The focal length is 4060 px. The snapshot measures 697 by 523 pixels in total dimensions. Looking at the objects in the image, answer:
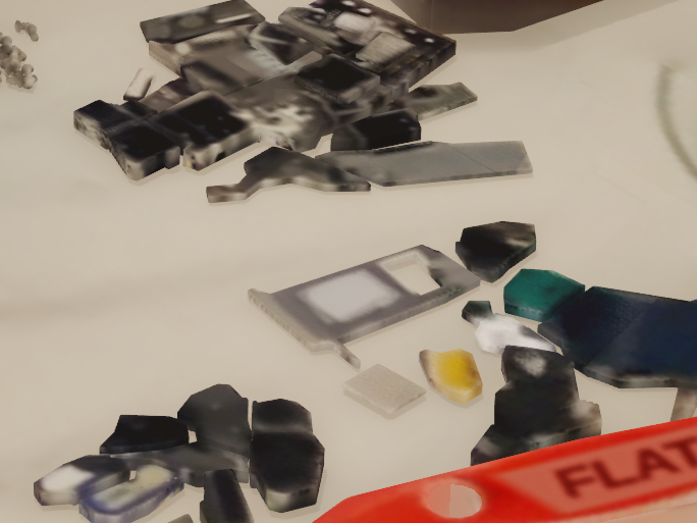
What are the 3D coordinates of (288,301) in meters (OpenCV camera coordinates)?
(-0.010, 0.007, 0.692)

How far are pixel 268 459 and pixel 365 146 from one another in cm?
10.0

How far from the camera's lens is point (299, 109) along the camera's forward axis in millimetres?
741

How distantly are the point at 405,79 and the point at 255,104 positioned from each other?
0.096 feet

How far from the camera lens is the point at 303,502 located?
2.119 feet

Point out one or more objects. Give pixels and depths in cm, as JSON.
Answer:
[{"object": "grey-brown flat block", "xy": [226, 52], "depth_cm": 75.6}, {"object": "red paint brush", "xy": [558, 505], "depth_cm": 62.9}]

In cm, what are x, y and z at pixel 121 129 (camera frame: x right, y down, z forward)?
(-4.1, -2.4, 73.2)

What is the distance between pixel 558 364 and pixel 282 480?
0.188ft

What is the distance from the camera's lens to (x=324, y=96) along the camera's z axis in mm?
743

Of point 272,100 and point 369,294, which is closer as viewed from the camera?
point 369,294

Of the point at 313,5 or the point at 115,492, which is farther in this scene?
the point at 313,5

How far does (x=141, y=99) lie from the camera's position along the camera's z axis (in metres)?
0.74

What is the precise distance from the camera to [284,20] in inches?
30.05

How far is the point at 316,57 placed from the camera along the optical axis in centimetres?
75.6

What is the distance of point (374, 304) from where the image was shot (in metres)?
0.69

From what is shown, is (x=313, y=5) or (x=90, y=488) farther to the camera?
(x=313, y=5)

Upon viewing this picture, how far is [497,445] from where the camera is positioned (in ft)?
2.16
